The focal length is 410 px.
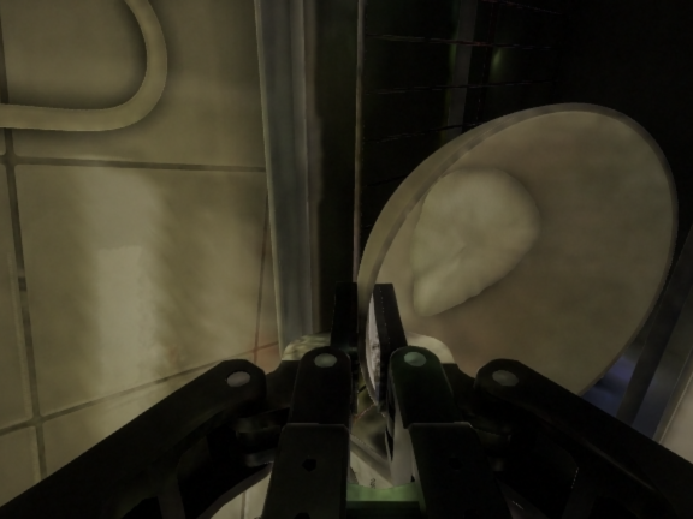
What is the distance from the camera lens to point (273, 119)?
17.3cm

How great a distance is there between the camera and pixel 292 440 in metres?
0.07

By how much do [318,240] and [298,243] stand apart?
0.01 meters

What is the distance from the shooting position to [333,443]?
0.224 feet

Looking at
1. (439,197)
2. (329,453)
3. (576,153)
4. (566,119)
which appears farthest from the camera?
(439,197)

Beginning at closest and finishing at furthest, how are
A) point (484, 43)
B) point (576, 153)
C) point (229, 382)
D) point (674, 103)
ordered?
point (229, 382) < point (576, 153) < point (484, 43) < point (674, 103)

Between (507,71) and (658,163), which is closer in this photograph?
(658,163)

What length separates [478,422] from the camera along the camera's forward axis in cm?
8.8

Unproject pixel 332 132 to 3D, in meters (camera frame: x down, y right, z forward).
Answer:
(-0.057, -0.006, 0.186)

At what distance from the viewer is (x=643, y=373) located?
201mm

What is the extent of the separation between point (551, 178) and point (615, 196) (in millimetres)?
23

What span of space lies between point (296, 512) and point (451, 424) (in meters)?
0.03

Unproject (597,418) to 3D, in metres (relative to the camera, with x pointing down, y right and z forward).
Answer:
(0.030, 0.048, 0.078)

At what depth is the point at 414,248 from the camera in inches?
7.29

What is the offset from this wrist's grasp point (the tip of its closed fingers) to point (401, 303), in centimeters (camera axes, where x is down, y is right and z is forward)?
(0.3, 1.9, 4.8)

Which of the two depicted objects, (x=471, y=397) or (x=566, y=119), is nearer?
(x=471, y=397)

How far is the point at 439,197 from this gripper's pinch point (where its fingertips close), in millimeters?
64

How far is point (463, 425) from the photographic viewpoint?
0.237ft

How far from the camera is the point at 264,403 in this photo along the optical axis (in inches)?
3.51

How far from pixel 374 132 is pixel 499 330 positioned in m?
0.11

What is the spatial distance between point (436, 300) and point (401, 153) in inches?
3.36

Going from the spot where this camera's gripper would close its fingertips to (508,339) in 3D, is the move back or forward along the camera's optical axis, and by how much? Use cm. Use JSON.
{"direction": "forward", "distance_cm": 5.2}

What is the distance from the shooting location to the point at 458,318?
0.20m

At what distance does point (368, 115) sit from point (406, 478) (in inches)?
6.48

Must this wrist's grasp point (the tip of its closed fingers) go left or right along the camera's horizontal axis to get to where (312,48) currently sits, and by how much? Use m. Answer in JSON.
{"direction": "left", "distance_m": 0.019}

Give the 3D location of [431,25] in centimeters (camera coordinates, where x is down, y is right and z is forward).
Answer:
(-11.9, 4.3, 21.0)

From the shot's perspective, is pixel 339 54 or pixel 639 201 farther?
pixel 339 54
